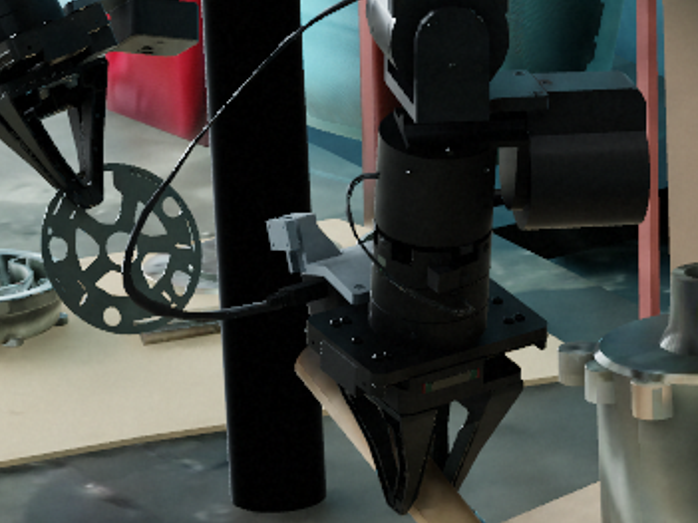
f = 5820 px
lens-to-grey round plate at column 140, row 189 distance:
3.31m
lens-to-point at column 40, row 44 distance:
3.25m
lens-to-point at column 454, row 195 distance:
2.74m
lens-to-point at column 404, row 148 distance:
2.74m
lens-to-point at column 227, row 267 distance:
3.09m
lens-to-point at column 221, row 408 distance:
3.28m
